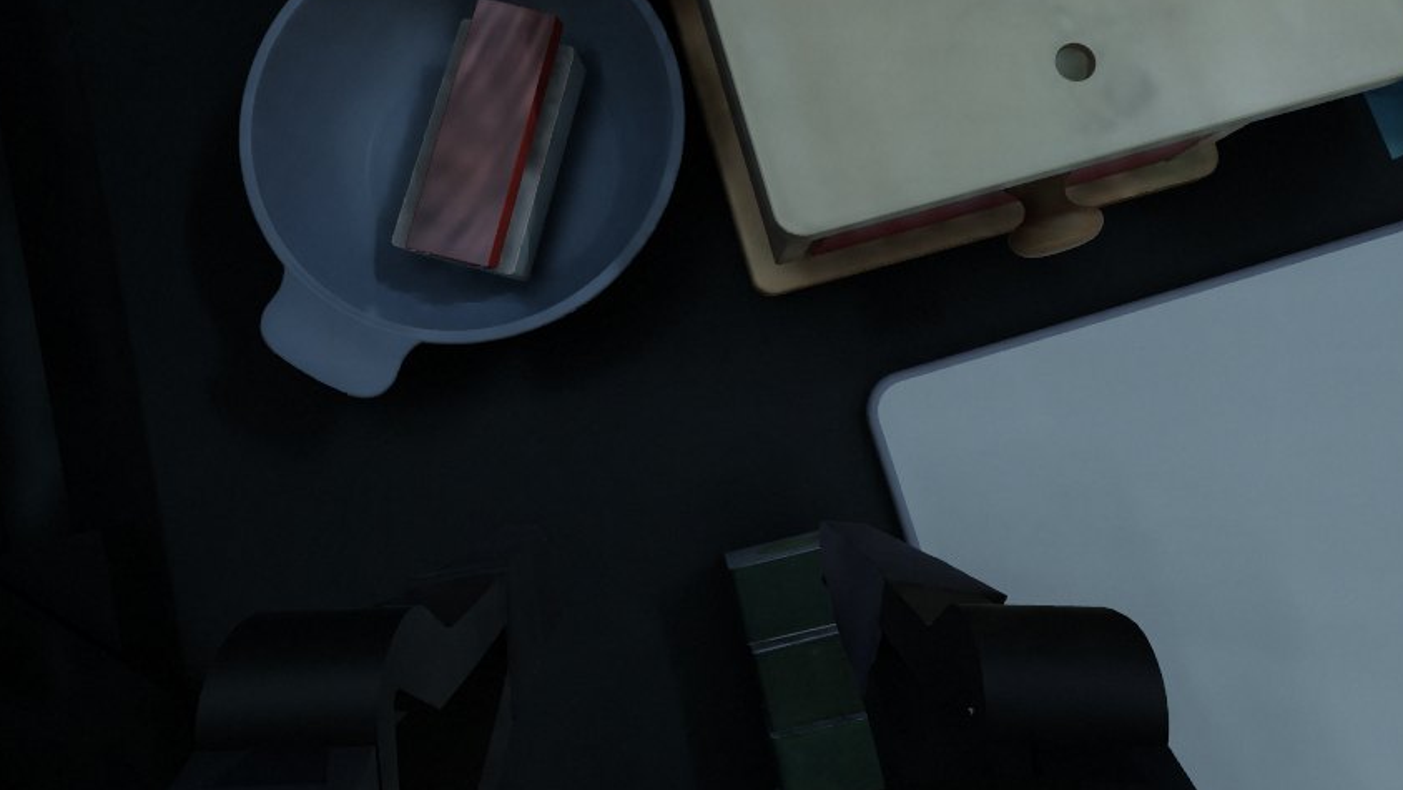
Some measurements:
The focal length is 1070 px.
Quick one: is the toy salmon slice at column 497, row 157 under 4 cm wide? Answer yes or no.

yes

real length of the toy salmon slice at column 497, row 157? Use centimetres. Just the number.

7.5

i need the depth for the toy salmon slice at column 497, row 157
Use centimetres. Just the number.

30.0

